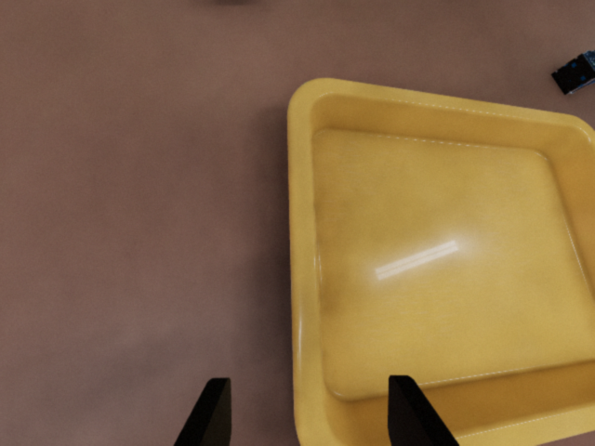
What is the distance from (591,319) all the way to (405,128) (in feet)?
0.847

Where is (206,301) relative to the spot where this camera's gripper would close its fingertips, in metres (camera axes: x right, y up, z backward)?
(-0.067, 0.002, -0.075)

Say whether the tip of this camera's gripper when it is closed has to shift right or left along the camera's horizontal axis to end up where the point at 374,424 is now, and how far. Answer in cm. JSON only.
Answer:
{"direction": "right", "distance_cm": 4.3}

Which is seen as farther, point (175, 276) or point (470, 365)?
point (470, 365)

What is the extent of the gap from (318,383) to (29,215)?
0.689 feet

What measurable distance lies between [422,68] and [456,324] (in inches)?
10.71

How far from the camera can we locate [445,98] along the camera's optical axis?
0.594 feet

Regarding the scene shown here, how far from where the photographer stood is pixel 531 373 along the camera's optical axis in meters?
0.167

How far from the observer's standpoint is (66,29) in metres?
0.166

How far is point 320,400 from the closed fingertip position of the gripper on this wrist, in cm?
6.0

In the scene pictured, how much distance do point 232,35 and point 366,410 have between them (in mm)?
327

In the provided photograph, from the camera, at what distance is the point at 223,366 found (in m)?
0.135

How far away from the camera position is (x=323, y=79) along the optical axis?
160 millimetres

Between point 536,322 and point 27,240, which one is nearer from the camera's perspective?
point 27,240

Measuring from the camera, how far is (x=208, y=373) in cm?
13.3

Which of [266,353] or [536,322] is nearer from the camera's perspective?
[266,353]

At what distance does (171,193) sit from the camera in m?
0.153

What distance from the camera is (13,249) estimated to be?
128 mm

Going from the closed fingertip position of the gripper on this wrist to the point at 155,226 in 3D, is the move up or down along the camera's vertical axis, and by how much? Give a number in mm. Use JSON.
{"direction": "up", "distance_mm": 54}

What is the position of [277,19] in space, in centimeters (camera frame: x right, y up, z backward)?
(-2.1, 21.0, -21.0)

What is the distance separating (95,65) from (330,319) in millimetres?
272

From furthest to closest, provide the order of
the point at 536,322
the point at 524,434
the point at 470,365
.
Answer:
the point at 536,322 > the point at 470,365 > the point at 524,434

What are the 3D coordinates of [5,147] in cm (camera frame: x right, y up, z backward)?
(-20.0, 5.2, -13.9)

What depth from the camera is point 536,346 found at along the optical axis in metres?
0.179

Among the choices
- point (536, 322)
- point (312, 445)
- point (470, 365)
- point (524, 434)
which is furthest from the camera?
point (536, 322)

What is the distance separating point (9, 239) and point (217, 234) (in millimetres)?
124

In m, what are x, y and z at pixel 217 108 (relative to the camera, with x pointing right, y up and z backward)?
(-0.069, 0.099, -0.175)
